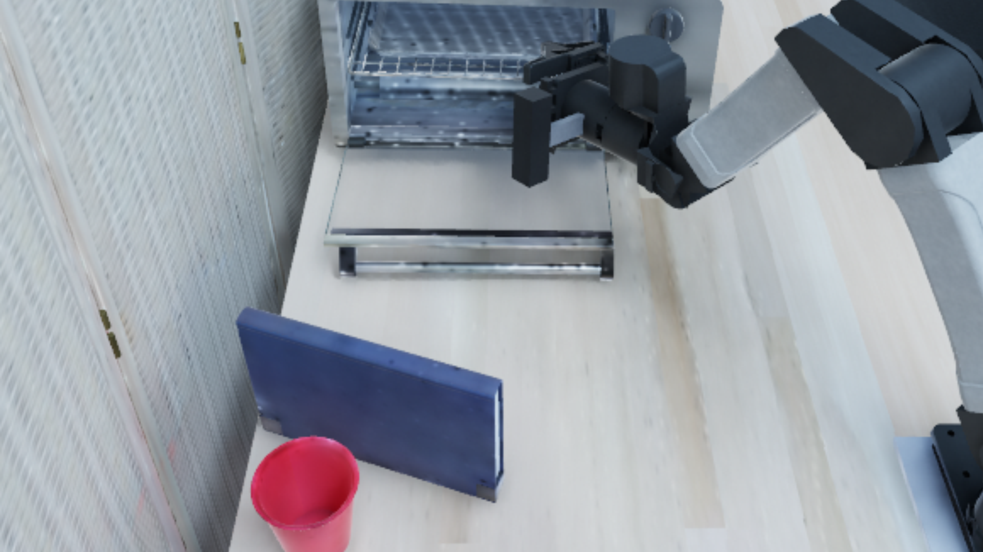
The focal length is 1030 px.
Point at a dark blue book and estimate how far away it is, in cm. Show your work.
Pixel: (417, 424)
Opposite edges: (247, 368), (503, 442)
Span in the image = sqrt((503 - 247)**2 + (442 - 368)**2) = 266 px
True span ~ 21.8 cm
Distance from the camera = focal length * true span / span in the image = 1030 * 21.8 / 266 = 84.4 cm
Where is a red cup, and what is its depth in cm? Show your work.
Pixel: (312, 535)
Opposite edges: (250, 492), (352, 508)
Span in the image = sqrt((352 - 250)**2 + (508 - 492)**2) = 103 px
True span ~ 7.5 cm
Distance from the camera = focal length * true span / span in the image = 1030 * 7.5 / 103 = 75.0 cm
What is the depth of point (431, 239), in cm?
101.8
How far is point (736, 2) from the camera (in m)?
1.457
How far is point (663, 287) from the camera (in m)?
1.032
